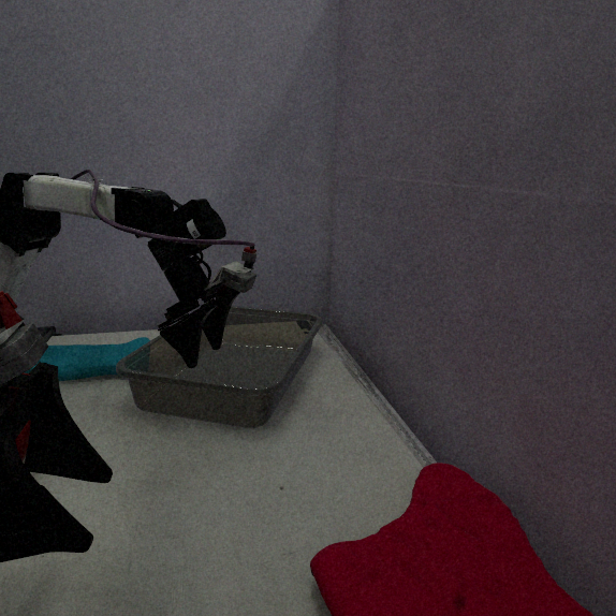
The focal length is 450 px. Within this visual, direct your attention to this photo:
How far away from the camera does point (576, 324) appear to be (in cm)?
48.8

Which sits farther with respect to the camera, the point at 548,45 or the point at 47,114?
the point at 47,114

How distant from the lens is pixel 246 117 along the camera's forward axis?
1.20 meters

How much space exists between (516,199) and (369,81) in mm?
581

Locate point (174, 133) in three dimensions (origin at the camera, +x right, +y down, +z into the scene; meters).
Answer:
(-0.352, -0.458, 1.169)

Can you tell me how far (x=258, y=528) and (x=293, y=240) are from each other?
0.90 m

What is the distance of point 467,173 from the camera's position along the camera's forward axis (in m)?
0.66

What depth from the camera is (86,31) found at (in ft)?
3.47

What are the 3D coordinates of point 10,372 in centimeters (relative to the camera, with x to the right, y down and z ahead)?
(-21.3, 4.6, 31.6)

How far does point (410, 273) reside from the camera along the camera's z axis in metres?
0.86

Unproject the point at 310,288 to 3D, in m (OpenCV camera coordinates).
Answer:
(0.006, -0.062, 1.389)

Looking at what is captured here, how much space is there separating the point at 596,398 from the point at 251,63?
109.6 cm

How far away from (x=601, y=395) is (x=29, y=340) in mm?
519

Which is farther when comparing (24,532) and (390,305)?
(390,305)

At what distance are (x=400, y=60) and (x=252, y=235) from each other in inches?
24.25

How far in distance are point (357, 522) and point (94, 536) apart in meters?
0.33

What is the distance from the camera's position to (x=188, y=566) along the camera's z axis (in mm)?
511

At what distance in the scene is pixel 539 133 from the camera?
20.50 inches

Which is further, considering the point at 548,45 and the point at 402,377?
the point at 402,377

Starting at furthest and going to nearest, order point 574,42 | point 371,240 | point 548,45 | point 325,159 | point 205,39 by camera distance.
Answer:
point 325,159 > point 205,39 > point 371,240 > point 548,45 > point 574,42

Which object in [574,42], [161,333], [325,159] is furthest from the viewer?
[325,159]

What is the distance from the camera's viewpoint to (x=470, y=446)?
0.70m

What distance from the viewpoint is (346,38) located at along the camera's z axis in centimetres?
113.3
